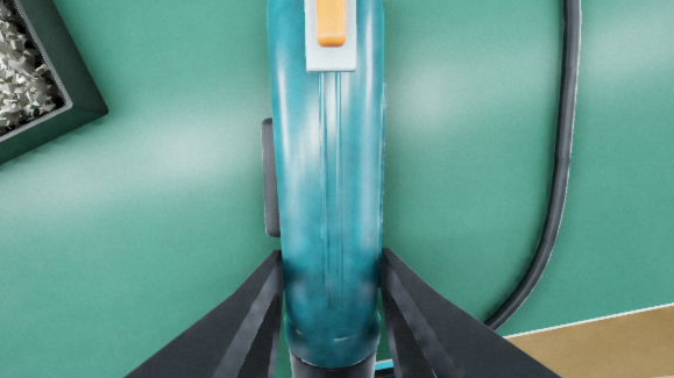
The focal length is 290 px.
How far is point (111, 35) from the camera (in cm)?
11.9
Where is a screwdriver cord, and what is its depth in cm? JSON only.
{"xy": [559, 163], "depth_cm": 11.7}
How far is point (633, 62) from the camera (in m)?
0.118
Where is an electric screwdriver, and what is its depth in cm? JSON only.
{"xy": [311, 88], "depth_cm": 8.3}
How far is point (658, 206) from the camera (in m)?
0.124
